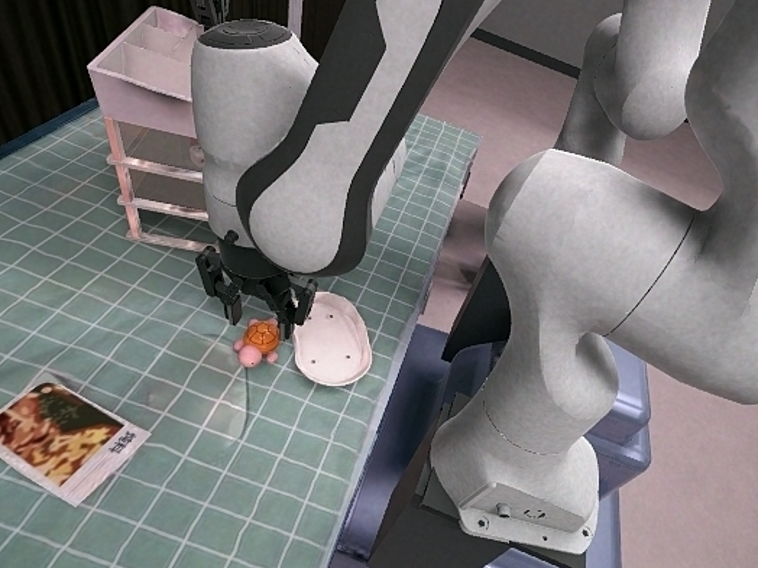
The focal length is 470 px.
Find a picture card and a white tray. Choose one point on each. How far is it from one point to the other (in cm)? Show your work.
Picture card: pixel (44, 441), depth ≈ 48.8 cm
White tray: pixel (334, 349), depth ≈ 65.8 cm
Gap in the image plane ≈ 28.8 cm
Depth gap = 65.8 − 48.8 = 17.0 cm
Straight-line distance = √(gap in the image plane² + depth gap²) = √(28.8² + 17.0²) = 33.4 cm
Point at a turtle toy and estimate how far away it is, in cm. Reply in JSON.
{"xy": [268, 331], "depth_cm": 61.3}
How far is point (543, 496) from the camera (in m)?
0.503
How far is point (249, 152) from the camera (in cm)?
38.2
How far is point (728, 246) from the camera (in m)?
0.276
